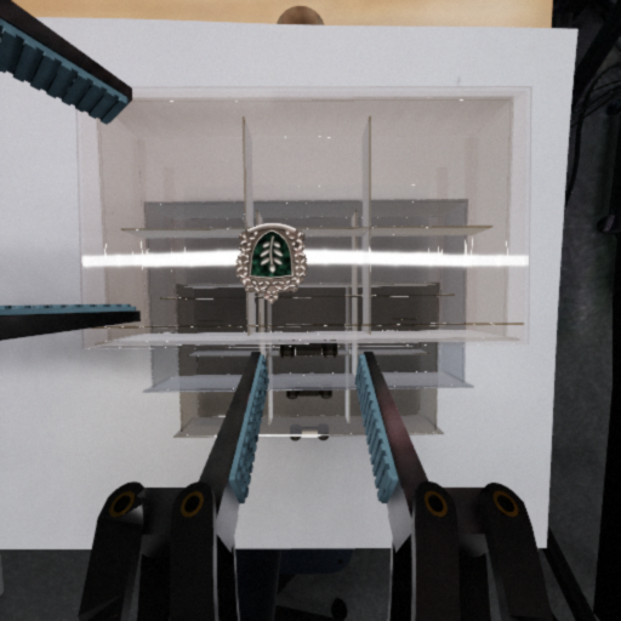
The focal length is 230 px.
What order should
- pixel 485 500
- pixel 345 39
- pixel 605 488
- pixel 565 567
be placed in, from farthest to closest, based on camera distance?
pixel 605 488
pixel 565 567
pixel 345 39
pixel 485 500

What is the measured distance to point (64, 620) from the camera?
894 millimetres

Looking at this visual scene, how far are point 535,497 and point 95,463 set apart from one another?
437mm

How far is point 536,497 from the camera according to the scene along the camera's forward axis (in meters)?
0.23

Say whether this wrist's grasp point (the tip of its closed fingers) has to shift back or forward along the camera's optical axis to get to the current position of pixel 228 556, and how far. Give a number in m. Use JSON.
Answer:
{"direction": "back", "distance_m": 0.054}

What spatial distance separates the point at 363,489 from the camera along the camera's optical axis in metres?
0.23

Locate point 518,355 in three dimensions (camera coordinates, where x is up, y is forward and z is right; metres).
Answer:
(-0.044, 0.226, 0.202)

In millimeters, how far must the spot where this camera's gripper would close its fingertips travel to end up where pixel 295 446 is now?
140

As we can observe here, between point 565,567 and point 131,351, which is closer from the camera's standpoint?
point 131,351

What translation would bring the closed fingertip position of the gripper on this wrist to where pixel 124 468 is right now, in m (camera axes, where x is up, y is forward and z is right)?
(-0.123, 0.094, -0.183)

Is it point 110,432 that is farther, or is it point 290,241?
point 110,432

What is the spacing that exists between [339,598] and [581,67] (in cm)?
196.2

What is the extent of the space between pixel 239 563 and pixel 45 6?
653 millimetres

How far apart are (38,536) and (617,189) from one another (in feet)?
4.93

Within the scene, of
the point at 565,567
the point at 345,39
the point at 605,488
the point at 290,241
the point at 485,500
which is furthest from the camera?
the point at 605,488

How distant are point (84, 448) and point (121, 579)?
0.839 ft

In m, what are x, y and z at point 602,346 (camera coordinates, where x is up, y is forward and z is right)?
(-0.131, 0.857, 1.071)

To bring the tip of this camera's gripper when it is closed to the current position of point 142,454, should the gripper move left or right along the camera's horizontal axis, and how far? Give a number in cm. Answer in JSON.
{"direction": "left", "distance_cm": 16.5}

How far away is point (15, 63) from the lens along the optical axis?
8.4cm

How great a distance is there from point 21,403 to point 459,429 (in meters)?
0.43

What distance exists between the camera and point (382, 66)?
0.21 meters

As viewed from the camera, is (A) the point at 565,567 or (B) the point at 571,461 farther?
(B) the point at 571,461

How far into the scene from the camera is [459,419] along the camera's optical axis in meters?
0.23

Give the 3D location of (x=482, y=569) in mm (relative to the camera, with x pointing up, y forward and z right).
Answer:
(-86, 77, 57)

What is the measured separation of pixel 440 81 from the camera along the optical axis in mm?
214

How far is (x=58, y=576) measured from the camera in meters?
0.89

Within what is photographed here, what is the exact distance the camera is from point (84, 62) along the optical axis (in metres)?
0.09
